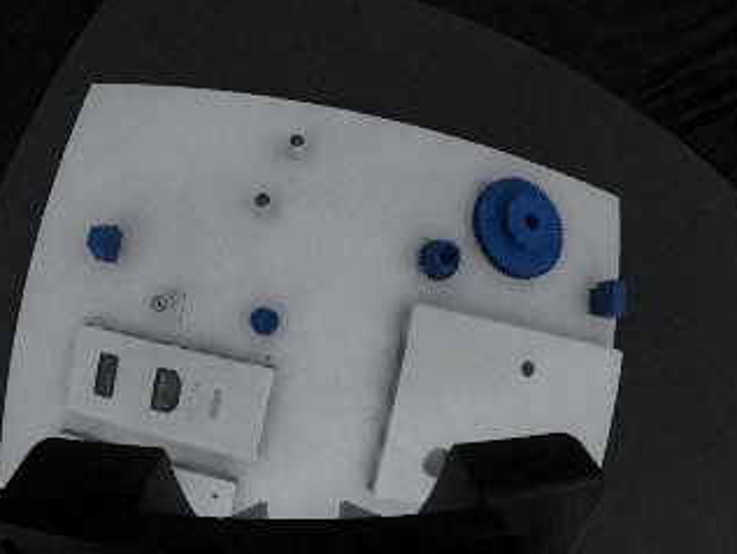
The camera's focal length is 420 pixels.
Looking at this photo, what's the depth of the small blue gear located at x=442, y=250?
236 millimetres
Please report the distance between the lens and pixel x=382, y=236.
241 millimetres
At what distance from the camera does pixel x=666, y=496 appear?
260 millimetres
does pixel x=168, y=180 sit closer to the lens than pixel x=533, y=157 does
Yep
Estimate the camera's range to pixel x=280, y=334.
222 millimetres
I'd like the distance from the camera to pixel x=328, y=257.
233 millimetres
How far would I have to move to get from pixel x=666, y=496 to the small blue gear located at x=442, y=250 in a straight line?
283 millimetres
